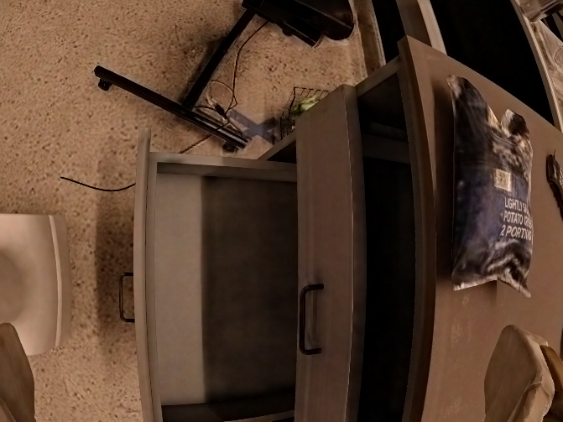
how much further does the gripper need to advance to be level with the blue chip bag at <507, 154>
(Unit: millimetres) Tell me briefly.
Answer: About 115 mm.
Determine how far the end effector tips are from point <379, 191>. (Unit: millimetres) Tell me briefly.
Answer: About 444 mm from point <379, 191>.
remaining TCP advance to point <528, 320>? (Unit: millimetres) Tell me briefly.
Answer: Approximately 145 mm.
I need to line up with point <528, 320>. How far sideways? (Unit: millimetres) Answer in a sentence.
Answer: That's 353 mm right.
